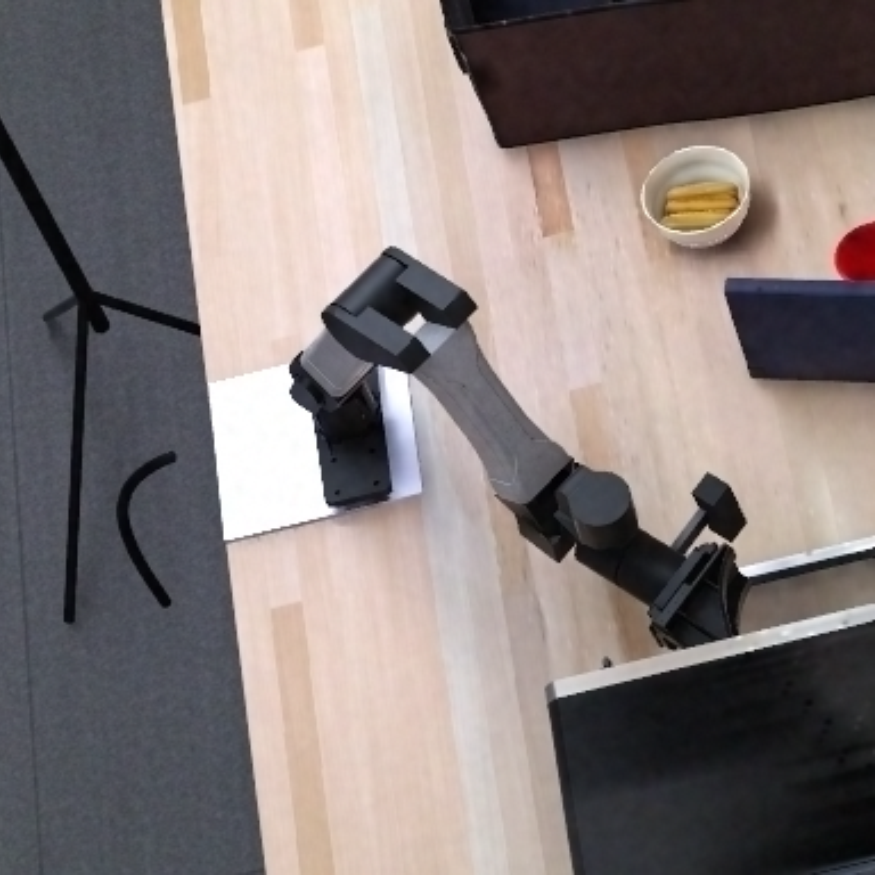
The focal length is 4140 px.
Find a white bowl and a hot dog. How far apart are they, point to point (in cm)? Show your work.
White bowl: at (702, 167), depth ≈ 421.3 cm
Hot dog: at (702, 194), depth ≈ 419.2 cm
Difference in the image plane ≈ 2.9 cm
Depth difference = 421.3 - 419.2 = 2.1 cm
Straight-line distance = sqrt(difference in the image plane^2 + depth difference^2) = sqrt(2.9^2 + 2.1^2) = 3.6 cm
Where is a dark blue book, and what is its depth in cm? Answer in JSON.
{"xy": [810, 313], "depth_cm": 395.9}
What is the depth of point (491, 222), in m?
4.28
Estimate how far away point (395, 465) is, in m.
4.13
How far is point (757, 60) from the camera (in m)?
4.19
